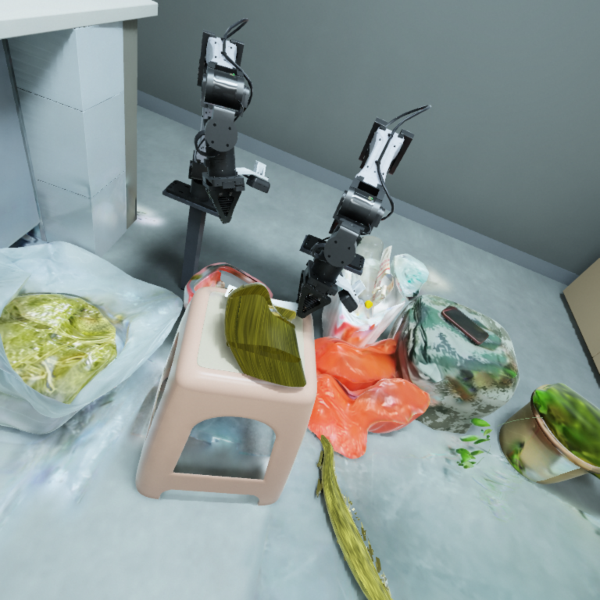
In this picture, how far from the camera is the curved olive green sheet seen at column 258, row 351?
73 cm
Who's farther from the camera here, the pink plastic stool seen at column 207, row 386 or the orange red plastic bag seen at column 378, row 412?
The orange red plastic bag
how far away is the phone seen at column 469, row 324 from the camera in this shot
127 cm
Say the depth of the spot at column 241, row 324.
69 cm
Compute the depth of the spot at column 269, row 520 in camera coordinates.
100 cm
